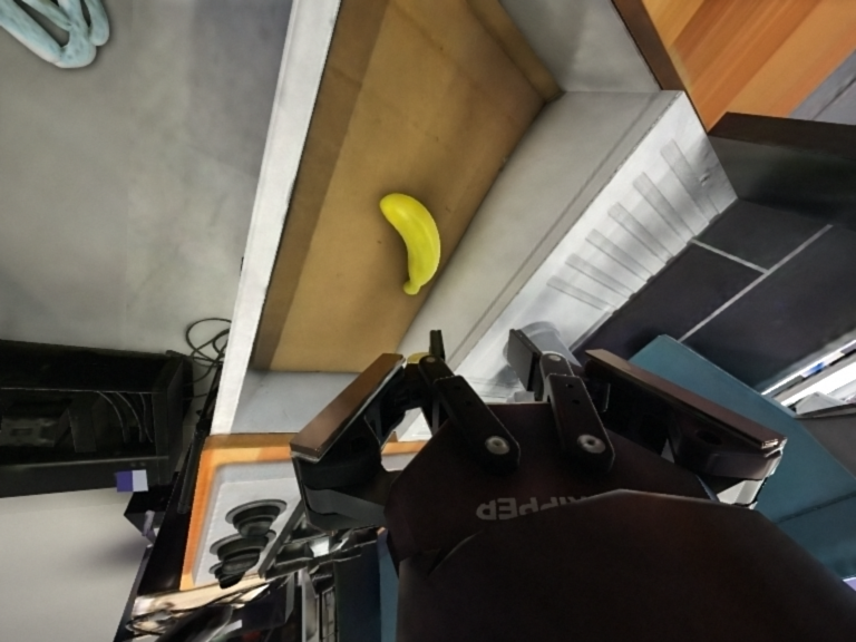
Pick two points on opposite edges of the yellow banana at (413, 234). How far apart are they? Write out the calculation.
True span ≈ 7.6 cm
Opposite edges: (401, 194), (427, 281)
Apparent span = √((427 - 401)² + (281 - 194)²) = 91 px
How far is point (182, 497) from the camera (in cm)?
33.7
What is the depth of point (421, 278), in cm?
23.9
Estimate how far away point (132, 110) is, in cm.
45.4
